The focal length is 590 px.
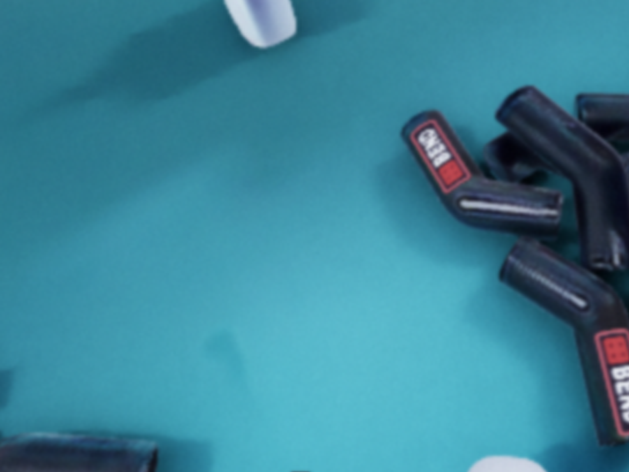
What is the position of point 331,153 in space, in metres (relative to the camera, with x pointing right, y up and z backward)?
(0.012, 0.041, -0.290)

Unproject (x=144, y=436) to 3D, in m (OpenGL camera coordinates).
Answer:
(-0.055, -0.071, -0.263)

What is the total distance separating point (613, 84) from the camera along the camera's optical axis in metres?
0.27

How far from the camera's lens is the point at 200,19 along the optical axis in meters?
0.34

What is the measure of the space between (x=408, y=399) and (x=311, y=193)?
10.1 centimetres

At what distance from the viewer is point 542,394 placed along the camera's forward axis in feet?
0.74

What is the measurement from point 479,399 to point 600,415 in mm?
47

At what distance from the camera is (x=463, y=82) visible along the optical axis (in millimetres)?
287

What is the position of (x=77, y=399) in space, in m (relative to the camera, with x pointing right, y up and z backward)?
(-0.082, -0.058, -0.276)

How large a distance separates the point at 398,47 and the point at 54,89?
176 mm

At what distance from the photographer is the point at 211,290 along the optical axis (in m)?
0.28

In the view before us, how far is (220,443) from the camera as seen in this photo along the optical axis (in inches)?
10.01

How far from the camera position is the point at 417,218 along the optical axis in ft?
0.87

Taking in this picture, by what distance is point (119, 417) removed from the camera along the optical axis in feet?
0.88

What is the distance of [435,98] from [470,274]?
0.09 meters

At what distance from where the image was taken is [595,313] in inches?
8.25
